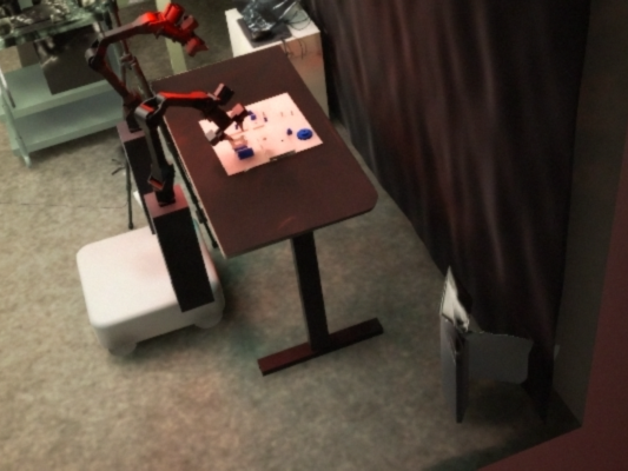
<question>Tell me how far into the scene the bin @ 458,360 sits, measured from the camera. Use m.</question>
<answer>It's 3.29 meters away.</answer>
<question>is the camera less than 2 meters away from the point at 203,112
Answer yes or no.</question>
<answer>no</answer>
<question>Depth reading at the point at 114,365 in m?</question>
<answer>3.94 meters.</answer>
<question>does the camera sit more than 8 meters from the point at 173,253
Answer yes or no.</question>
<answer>no</answer>
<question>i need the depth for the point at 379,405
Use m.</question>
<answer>Looks like 3.64 meters.</answer>
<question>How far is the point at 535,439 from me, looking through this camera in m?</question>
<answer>Approximately 3.46 meters.</answer>
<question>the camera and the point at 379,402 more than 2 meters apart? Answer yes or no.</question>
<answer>yes</answer>
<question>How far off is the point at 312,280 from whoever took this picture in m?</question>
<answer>The point at 312,280 sits about 3.57 meters away.</answer>
